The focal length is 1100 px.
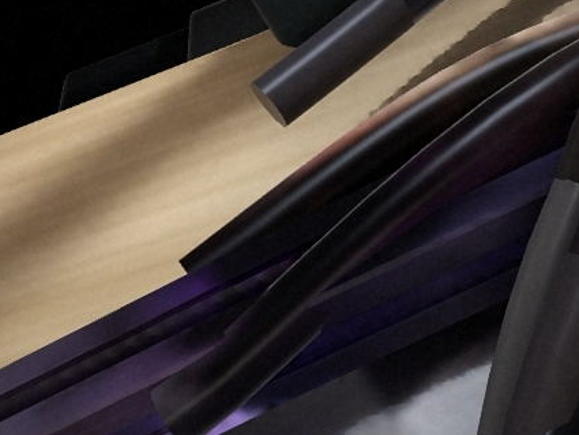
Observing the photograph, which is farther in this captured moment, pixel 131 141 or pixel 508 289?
pixel 131 141

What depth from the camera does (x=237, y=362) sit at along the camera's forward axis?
0.18 meters

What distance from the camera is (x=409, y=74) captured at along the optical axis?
25.4 cm

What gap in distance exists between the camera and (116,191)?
10.82 inches

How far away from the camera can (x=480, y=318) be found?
193 mm

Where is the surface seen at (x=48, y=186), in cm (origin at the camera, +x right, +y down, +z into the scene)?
(-6.3, -0.8, 29.0)

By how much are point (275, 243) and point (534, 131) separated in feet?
0.15

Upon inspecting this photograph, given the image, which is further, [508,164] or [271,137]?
[271,137]

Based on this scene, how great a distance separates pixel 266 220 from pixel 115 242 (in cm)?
7.6

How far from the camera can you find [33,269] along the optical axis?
0.27m

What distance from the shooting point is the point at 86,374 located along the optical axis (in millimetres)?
196

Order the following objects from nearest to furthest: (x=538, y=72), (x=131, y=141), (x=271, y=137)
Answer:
(x=538, y=72), (x=271, y=137), (x=131, y=141)

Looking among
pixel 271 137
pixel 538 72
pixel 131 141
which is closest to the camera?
pixel 538 72

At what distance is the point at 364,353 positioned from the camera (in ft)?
0.61

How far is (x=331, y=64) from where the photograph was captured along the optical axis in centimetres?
22.6

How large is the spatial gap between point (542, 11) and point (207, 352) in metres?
0.12

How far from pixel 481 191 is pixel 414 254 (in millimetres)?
15

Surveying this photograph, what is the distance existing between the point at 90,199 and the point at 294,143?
57 mm

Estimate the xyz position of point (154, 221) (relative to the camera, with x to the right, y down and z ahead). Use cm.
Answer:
(-3.2, 0.1, 26.0)

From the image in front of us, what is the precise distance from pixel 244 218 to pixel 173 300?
0.02 metres

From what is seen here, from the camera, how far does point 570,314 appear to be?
0.465 feet

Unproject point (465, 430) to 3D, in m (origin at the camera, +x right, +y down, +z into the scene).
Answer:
(0.029, 0.035, 0.181)
